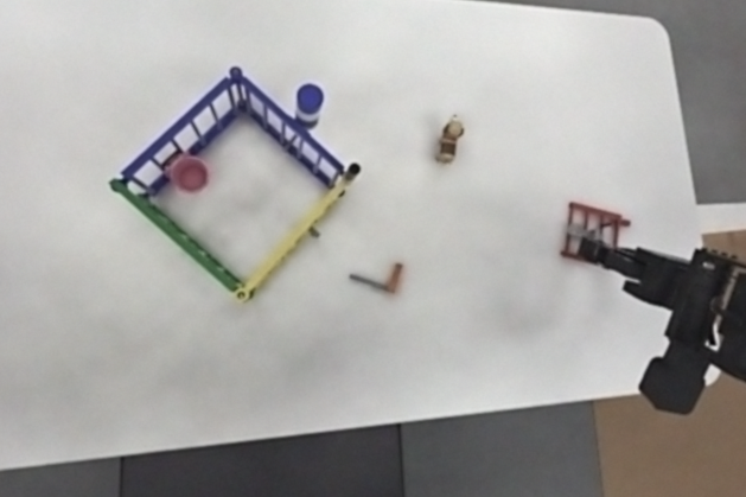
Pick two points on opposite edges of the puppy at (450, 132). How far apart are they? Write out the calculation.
Real size ≈ 6.7 cm
Edges: (441, 162), (456, 115)
Apparent size = √((456 - 441)² + (162 - 115)²) = 49 px
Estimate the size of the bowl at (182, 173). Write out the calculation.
Real size ≈ 5.7 cm
Edges: (171, 154), (203, 189)
Apparent size = √((203 - 171)² + (189 - 154)²) = 47 px
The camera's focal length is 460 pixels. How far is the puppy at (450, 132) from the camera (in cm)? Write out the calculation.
Depth = focal length · real size / apparent size = 460 · 6.7 / 49 = 62.9 cm
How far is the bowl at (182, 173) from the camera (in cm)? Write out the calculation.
Depth = focal length · real size / apparent size = 460 · 5.7 / 47 = 55.8 cm
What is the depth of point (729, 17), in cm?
194.2
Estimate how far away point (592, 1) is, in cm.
179.0
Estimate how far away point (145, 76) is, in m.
0.58
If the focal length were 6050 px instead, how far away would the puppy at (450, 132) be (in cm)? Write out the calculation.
Depth = focal length · real size / apparent size = 6050 · 6.7 / 49 = 827.2 cm
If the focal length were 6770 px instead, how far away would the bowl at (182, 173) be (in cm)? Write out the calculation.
Depth = focal length · real size / apparent size = 6770 · 5.7 / 47 = 821.0 cm
